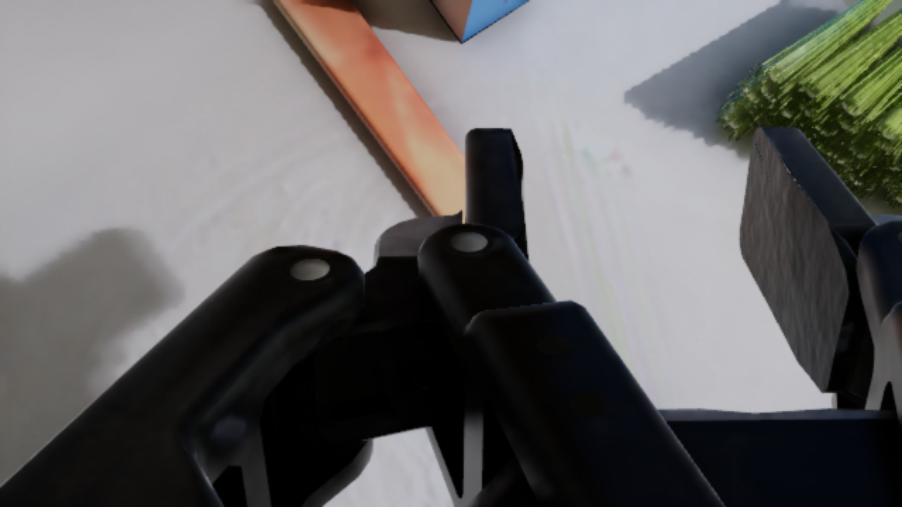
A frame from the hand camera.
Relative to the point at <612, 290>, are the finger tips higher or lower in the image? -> Higher.
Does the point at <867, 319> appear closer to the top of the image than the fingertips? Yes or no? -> No.
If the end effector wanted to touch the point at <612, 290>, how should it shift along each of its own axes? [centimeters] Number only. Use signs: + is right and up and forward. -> 1.8, -8.0, 10.2
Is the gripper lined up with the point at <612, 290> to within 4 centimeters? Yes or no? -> No.
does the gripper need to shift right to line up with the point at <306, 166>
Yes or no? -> No.
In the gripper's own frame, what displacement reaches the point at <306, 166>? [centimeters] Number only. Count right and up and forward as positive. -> -6.6, -4.9, 11.7
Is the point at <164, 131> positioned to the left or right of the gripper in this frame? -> left
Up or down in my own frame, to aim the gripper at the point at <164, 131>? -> down
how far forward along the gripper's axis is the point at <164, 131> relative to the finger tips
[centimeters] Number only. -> 12.0
